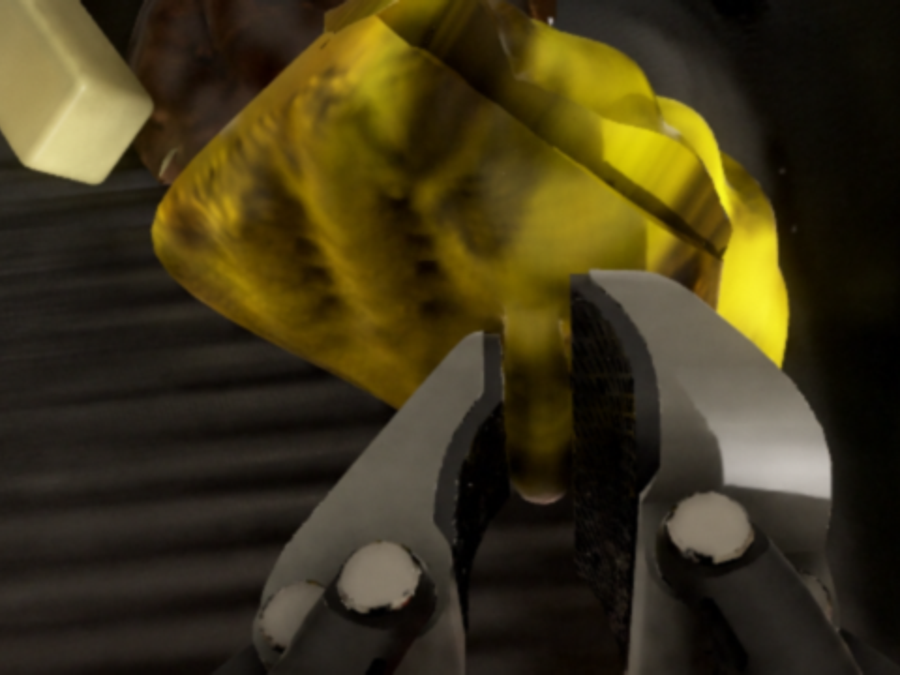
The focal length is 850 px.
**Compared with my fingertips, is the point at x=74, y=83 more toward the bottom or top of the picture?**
The point at x=74, y=83 is nearer the top of the picture than the fingertips.

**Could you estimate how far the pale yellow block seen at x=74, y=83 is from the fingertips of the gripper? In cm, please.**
The fingertips are 25.9 centimetres from the pale yellow block seen at x=74, y=83.

